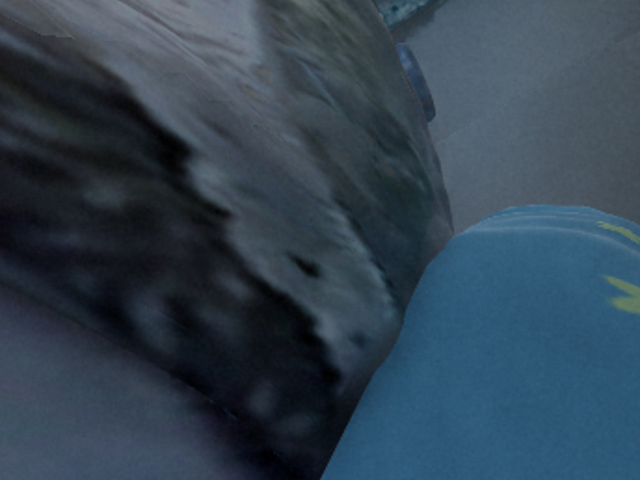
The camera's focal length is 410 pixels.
[INFO] real distance the surface at (527, 239) to the surface at (384, 415): 0.124 meters.
[INFO] closer to camera (the surface at (134, 389) vs the surface at (527, 239)): The surface at (134, 389).
[INFO] greater camera distance (the surface at (328, 192), the surface at (384, 415)): The surface at (328, 192).
[INFO] dist the surface at (490, 454) to the surface at (233, 384): 0.047 meters.
[INFO] d(the surface at (328, 192), the surface at (134, 389)): 0.071 meters.
[INFO] depth at the surface at (490, 454): 0.058 meters.
[INFO] the surface at (233, 384) distance from lens: 0.076 meters.
[INFO] the surface at (276, 335) depth: 0.077 meters.
